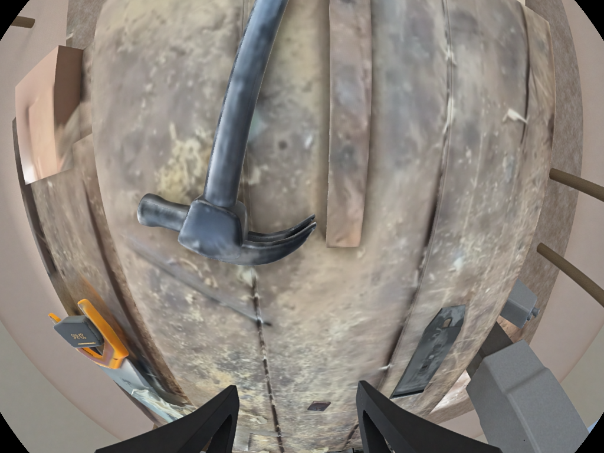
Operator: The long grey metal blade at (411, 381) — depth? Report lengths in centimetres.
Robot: 24.9 centimetres
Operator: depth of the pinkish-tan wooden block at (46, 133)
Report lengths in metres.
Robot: 0.132 metres
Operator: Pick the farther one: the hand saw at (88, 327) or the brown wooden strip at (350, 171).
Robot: the hand saw
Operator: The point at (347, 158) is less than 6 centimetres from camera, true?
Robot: no
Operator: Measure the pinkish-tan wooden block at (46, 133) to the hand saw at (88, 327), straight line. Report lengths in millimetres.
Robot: 228 millimetres
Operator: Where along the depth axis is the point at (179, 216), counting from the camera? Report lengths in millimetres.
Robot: 140 millimetres
